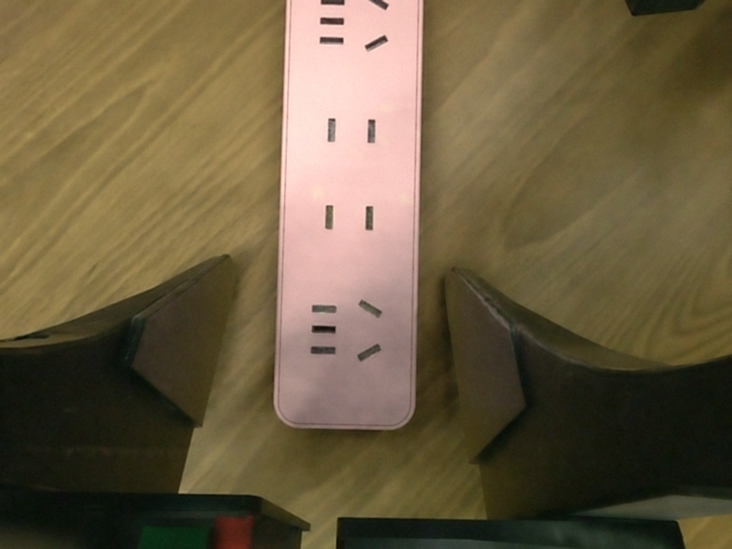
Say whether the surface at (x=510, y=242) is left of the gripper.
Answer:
no
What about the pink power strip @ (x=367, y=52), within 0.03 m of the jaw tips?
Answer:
no
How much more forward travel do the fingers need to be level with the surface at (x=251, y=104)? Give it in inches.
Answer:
2.3
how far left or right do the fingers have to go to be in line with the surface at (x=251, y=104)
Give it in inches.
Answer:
1.5 left
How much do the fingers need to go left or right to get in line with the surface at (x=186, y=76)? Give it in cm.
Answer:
6.3 left
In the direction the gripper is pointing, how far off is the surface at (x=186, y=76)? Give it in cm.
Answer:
6.7
